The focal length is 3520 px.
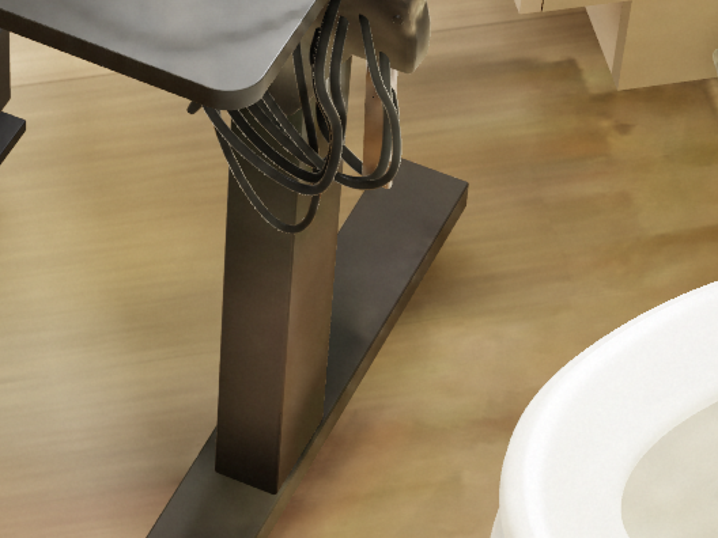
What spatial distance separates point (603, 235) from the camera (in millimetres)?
2794

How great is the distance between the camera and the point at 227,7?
1.887 metres

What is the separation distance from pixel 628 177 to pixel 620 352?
2.341ft

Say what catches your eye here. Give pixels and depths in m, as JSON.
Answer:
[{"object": "white toilet seat", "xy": [559, 469], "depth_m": 2.076}]

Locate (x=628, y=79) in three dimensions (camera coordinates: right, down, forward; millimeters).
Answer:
(222, -156, 2892)

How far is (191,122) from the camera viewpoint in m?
2.849

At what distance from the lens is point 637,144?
2861mm

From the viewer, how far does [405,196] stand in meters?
2.720

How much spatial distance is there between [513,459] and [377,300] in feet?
1.907

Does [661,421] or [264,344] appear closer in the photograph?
[661,421]

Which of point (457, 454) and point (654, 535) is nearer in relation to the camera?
point (654, 535)

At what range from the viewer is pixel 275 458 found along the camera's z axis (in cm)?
248.4

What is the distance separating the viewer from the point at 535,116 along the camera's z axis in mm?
2875

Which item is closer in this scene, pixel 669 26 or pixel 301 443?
pixel 301 443

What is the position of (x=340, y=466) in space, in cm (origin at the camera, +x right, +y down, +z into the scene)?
(-1.4, 14.8, 262.8)

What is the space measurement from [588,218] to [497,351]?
6.32 inches

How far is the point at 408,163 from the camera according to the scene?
2.744m

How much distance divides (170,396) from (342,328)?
0.144m
